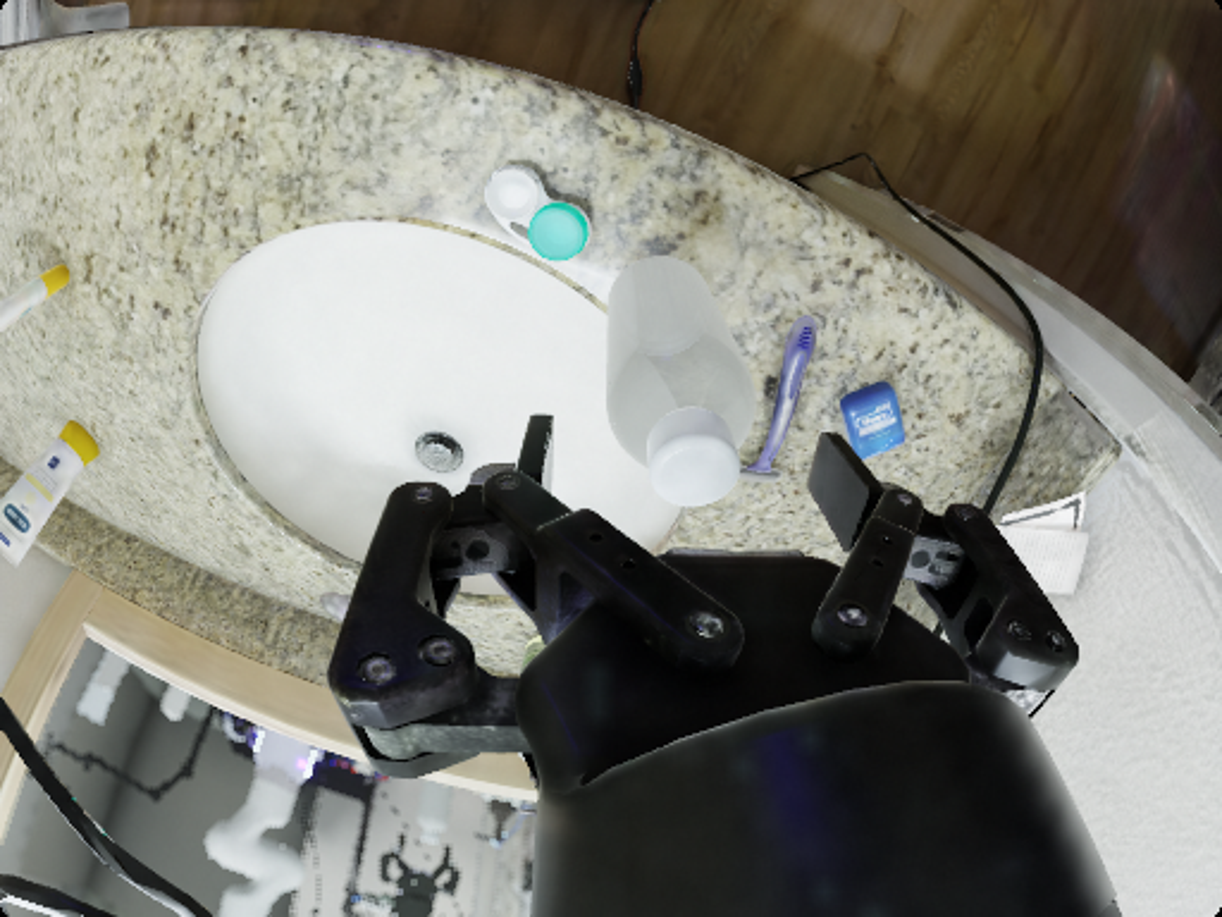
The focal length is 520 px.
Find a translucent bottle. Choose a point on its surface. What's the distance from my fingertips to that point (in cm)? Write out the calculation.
Where the fingertips would meet: at (684, 431), depth ≈ 17.3 cm
Translucent bottle: at (669, 314), depth ≈ 19.9 cm
Ahead = object depth − fingertip depth = 19.9 − 17.3 = 2.6 cm
Right of the fingertips ≈ -0.2 cm
Down from the fingertips ≈ -4.8 cm
Straight-line distance = √(ahead² + right² + down²) = √(2.6² + (-0.2)² + (-4.8)²) = 5.5 cm
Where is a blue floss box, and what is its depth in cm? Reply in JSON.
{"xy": [862, 423], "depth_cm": 31.6}
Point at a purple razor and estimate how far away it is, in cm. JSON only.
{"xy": [781, 419], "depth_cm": 31.1}
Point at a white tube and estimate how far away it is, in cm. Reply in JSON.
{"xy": [34, 490], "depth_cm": 28.3}
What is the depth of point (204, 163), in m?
0.220
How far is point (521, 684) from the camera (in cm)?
7.4
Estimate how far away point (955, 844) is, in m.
0.027
